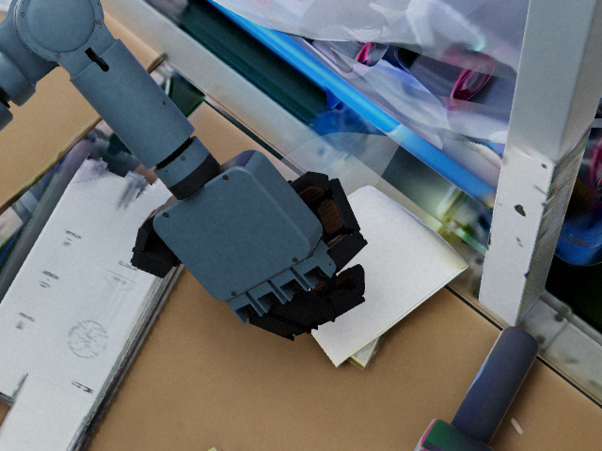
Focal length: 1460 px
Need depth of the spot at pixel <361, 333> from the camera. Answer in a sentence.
Seen from the camera, the spot at pixel <361, 333> lies at a depth of 1.23 m.
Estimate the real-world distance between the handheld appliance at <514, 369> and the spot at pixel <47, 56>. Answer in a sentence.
The direct distance between the handheld appliance at <514, 369> and the spot at pixel <47, 56> works out to 0.45 m.
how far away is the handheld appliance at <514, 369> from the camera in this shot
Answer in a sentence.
The photo places the handheld appliance at <514, 369> at a depth of 1.19 m.
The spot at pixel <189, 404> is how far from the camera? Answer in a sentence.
The camera depth at the spot at pixel <189, 404> is 1.23 m.
